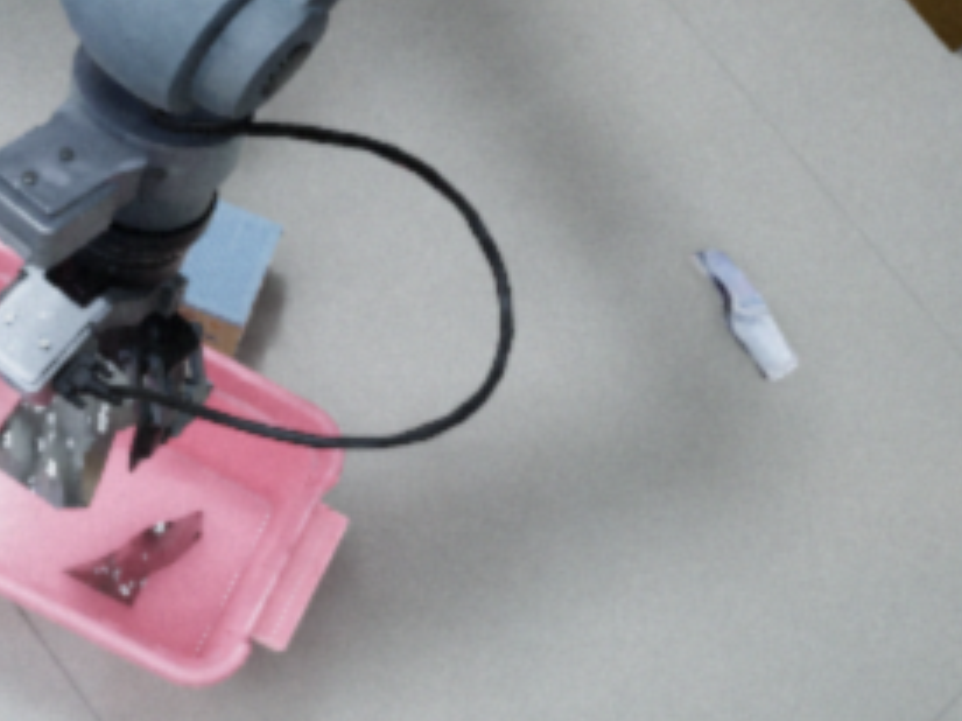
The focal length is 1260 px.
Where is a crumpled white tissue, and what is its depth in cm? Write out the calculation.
Pixel: (736, 302)
Endpoints: (710, 252), (779, 374)
Size in pixels = √((779 − 710)² + (374 − 252)²) = 140 px
Physical size ≈ 11.8 cm
Depth = focal length × physical size ÷ size in pixels = 1260 × 11.8 ÷ 140 = 106.2 cm
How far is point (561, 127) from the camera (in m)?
1.084
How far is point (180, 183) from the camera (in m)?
0.508
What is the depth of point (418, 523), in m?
0.944
